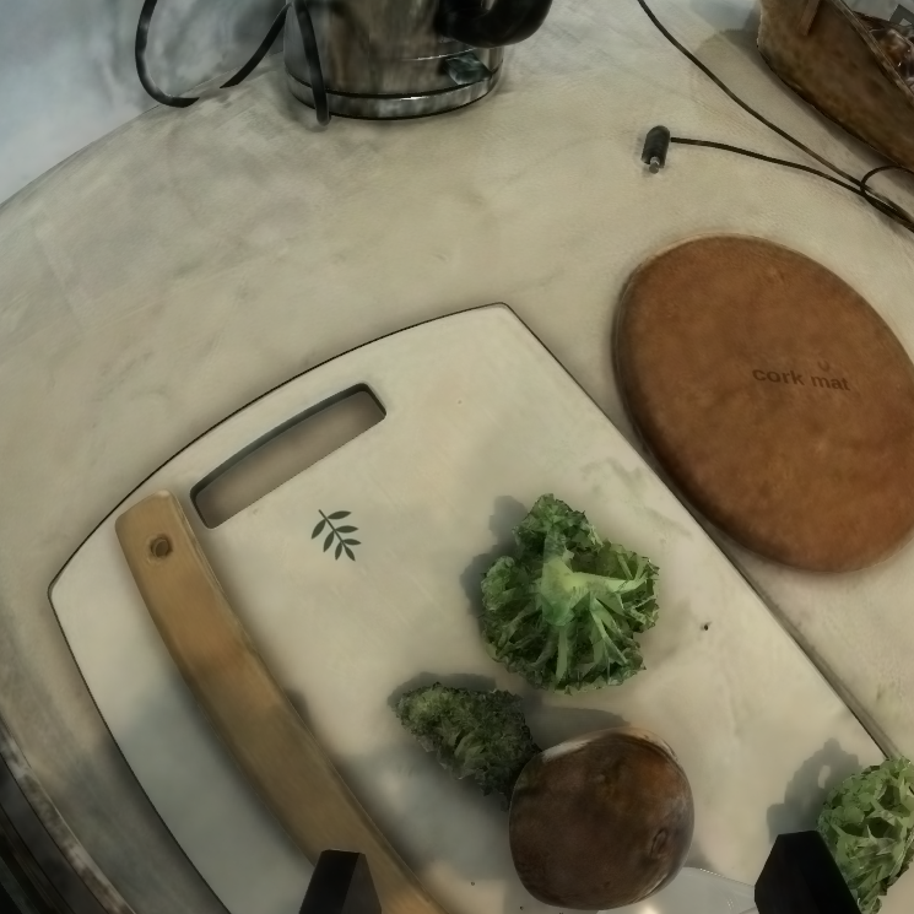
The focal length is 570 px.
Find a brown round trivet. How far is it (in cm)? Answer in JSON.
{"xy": [774, 470], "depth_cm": 22.2}
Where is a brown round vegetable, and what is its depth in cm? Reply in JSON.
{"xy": [589, 836], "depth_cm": 11.2}
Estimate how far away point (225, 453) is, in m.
0.181
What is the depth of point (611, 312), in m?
0.249
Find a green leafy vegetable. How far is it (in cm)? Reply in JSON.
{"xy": [551, 626], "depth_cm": 15.4}
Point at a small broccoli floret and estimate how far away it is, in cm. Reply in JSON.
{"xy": [444, 713], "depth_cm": 14.8}
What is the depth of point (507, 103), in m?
0.308
